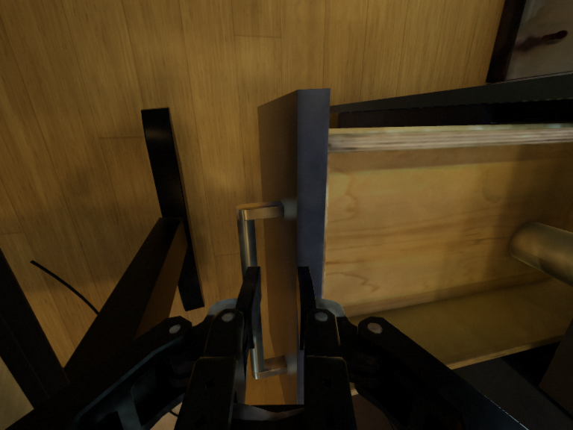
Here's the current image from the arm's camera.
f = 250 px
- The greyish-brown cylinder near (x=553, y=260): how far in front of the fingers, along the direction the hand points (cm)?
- 16.5 centimetres or so.
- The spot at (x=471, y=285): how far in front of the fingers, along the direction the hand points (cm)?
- 21.3 centimetres or so.
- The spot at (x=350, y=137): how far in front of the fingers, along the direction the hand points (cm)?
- 4.8 centimetres or so.
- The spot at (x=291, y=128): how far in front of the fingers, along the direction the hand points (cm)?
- 2.4 centimetres or so.
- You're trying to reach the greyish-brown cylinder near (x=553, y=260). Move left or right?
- Right, judging by the image.
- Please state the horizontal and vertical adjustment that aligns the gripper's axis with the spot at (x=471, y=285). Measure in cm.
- Move 29.3 centimetres to the right and 14.3 centimetres down.
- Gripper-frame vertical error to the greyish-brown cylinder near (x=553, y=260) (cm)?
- Go 7.5 centimetres down.
